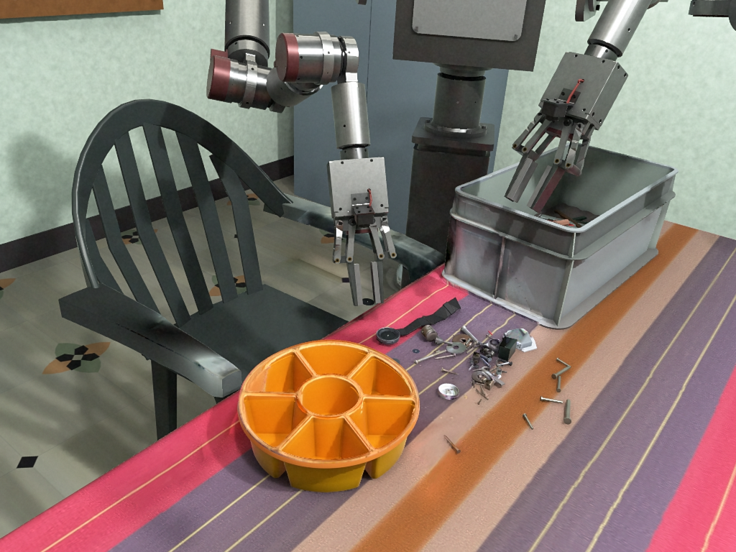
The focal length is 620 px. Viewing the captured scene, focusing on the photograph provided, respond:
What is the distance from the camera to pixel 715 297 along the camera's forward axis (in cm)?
109.0

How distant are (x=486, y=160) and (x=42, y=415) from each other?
52.34 inches

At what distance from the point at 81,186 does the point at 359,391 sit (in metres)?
0.649

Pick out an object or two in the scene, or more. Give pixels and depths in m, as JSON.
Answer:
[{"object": "orange divided tray", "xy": [328, 390], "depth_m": 0.759}, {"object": "dark grey wristwatch", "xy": [383, 335], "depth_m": 0.920}]

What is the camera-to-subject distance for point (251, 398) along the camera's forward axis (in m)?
0.717

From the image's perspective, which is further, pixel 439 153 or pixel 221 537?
pixel 439 153

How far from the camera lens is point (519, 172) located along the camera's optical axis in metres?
0.874

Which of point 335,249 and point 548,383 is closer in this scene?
point 548,383

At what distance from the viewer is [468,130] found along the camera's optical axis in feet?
4.226

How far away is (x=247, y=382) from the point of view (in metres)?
0.732

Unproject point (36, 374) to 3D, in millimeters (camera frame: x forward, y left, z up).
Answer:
(1819, 968, -286)

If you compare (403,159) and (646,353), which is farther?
(403,159)

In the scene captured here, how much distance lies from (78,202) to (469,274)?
0.672 metres

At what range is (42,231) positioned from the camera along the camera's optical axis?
2405 millimetres

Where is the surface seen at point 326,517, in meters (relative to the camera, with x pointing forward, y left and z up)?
(0.636, 0.042, -0.247)

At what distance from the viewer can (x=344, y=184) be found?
2.955ft

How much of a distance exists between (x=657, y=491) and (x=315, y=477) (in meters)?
0.379

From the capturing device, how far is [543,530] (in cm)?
63.6
